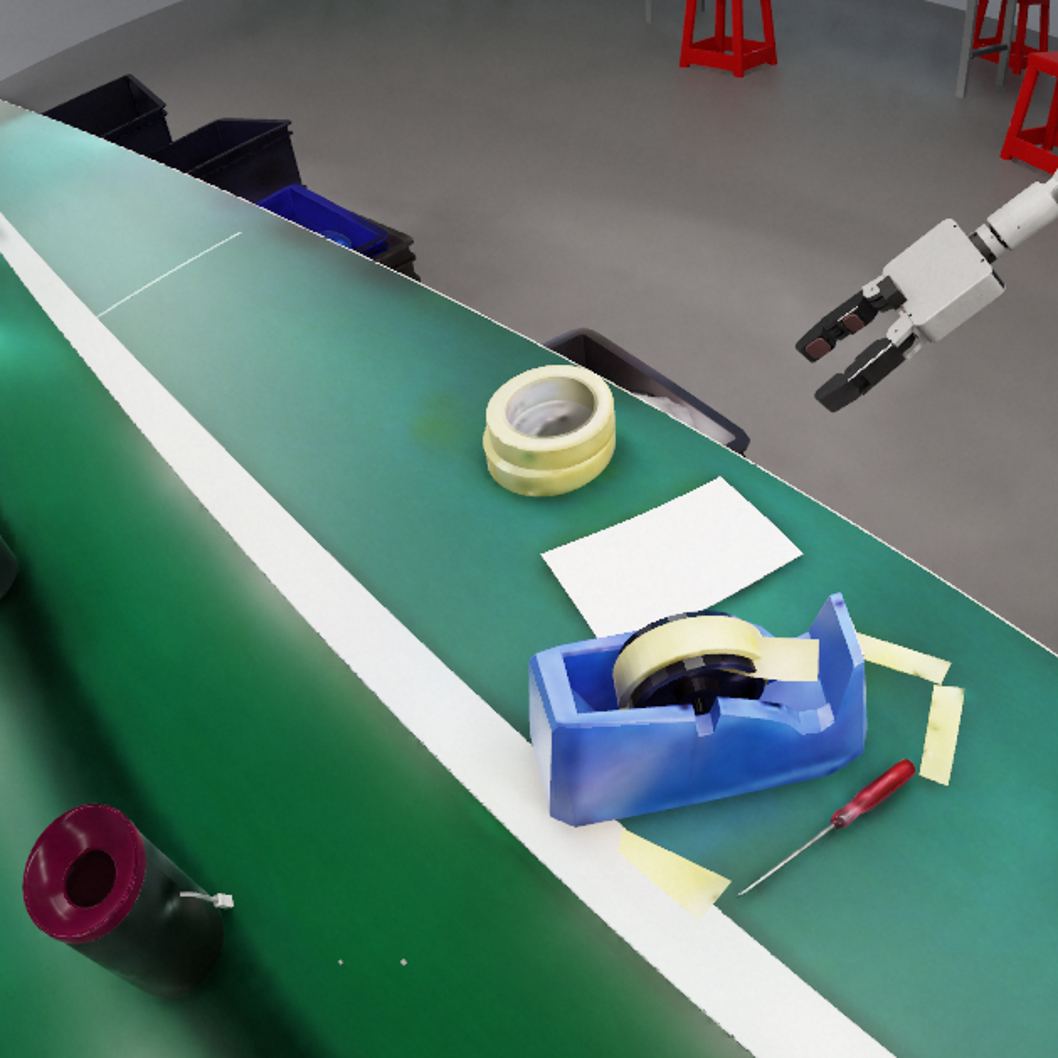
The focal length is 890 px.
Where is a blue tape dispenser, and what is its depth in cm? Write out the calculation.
Pixel: (606, 766)
Endpoints: (533, 743), (864, 677)
Span in pixels = sqrt((864 - 533)^2 + (743 - 677)^2) = 338 px
Actual span: about 18.0 cm
Depth = focal length * actual span / span in pixels = 890 * 18.0 / 338 = 47.4 cm
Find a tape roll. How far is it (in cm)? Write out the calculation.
Pixel: (567, 377)
Endpoints: (488, 430), (613, 405)
Span in pixels = sqrt((613 - 488)^2 + (430 - 405)^2) = 127 px
Actual span: about 9.7 cm
Depth = focal length * actual span / span in pixels = 890 * 9.7 / 127 = 68.0 cm
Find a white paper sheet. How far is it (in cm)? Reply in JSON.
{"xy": [668, 576], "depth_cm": 60.7}
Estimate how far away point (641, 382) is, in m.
1.390
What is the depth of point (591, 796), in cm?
47.6
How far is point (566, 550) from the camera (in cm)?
62.6
